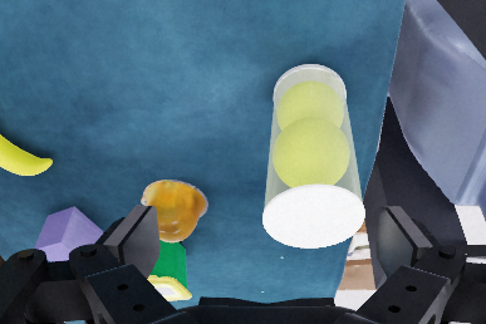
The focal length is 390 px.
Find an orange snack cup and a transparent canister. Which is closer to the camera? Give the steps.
Orange snack cup: at (187, 201), depth ≈ 49.0 cm
Transparent canister: at (318, 102), depth ≈ 32.2 cm
Compare the depths: 32.2 < 49.0
Closer: transparent canister
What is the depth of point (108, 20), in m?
0.34
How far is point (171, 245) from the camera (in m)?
0.58
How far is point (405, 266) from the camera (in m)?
0.09
